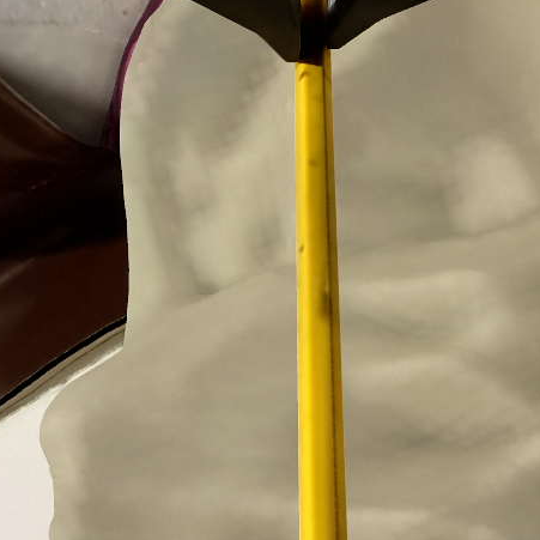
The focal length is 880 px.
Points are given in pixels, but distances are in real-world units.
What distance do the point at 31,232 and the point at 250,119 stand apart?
16.3 centimetres

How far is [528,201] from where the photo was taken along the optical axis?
1.001ft

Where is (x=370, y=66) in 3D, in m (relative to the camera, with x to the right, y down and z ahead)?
(0.038, -0.077, 0.336)

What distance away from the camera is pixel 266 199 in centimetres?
36.8

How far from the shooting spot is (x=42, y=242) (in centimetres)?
49.4

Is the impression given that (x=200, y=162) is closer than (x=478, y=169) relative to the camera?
No

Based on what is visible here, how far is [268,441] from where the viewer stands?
0.886ft

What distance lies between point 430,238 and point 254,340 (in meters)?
0.081

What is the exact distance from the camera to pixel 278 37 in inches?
6.27

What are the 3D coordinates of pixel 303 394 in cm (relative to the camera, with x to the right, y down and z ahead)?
(0.6, 2.1, 15.0)

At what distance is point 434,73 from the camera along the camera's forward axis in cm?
34.4

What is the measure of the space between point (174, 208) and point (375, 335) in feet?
0.464

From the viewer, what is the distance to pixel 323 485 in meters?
0.141

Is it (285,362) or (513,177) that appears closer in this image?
(285,362)

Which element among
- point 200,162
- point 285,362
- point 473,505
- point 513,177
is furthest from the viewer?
point 200,162

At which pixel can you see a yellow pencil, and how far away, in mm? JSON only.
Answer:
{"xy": [314, 465], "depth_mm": 143}

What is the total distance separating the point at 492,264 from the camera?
0.861 feet
